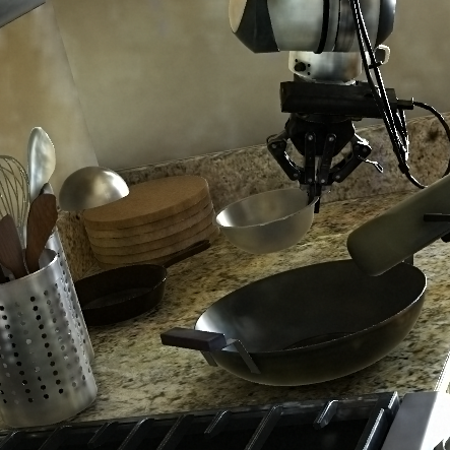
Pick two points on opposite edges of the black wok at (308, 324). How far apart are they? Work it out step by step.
Physical size ≈ 26.0 cm
Edges: (200, 352), (425, 296)
Size in pixels = √((425 − 200)² + (352 − 296)²) = 232 px
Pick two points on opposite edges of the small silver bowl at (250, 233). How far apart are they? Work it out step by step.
Physical size ≈ 11.3 cm
Edges: (224, 233), (313, 211)
Size in pixels = √((313 − 224)² + (233 − 211)²) = 92 px
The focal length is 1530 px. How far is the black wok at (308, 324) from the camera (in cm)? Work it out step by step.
Distance from the camera = focal length × physical size ÷ size in pixels = 1530 × 26.0 ÷ 232 = 171.5 cm
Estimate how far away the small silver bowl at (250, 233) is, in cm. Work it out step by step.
Distance from the camera = focal length × physical size ÷ size in pixels = 1530 × 11.3 ÷ 92 = 187.9 cm
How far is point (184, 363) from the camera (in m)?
1.851
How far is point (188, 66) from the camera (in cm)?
235.0
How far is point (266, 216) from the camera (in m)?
1.963
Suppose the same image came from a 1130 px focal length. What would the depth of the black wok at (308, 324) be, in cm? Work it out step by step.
Distance from the camera = focal length × physical size ÷ size in pixels = 1130 × 26.0 ÷ 232 = 126.6 cm
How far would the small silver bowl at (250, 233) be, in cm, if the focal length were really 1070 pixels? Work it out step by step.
Distance from the camera = focal length × physical size ÷ size in pixels = 1070 × 11.3 ÷ 92 = 131.4 cm
